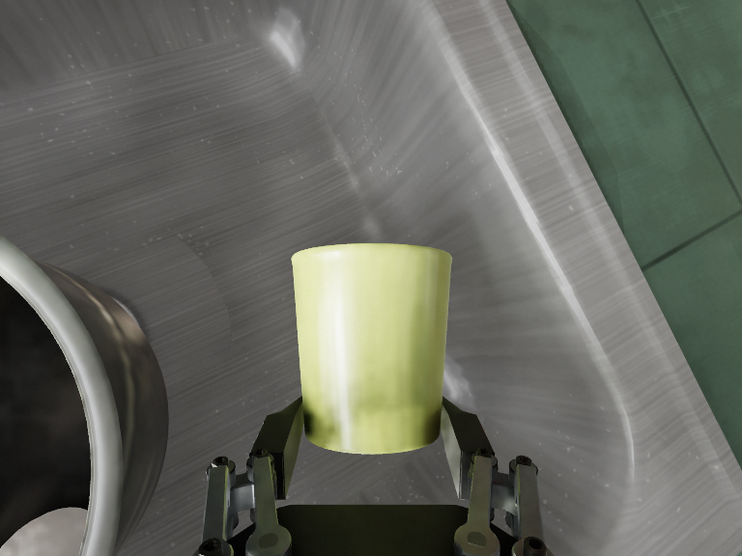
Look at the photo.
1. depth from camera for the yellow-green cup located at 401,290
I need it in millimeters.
That's 168 mm.
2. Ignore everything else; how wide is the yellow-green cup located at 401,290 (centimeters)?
I'd say 6.7 cm.
